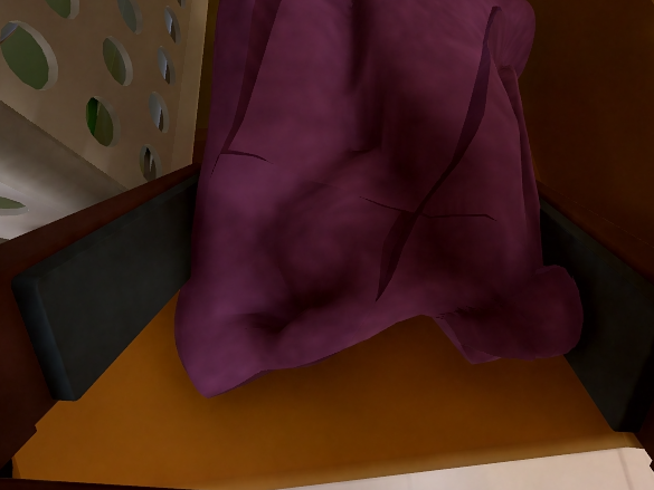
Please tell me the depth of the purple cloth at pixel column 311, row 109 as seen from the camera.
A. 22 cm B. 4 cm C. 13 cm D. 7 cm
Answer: D
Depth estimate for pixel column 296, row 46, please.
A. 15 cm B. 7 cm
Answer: B
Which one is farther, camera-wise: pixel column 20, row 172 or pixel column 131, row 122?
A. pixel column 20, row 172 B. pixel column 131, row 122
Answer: B
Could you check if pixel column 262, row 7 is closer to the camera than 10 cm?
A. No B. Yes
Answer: B
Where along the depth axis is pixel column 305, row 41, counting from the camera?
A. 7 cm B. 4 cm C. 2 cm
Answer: A
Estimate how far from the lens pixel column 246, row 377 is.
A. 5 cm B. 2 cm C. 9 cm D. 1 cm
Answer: C
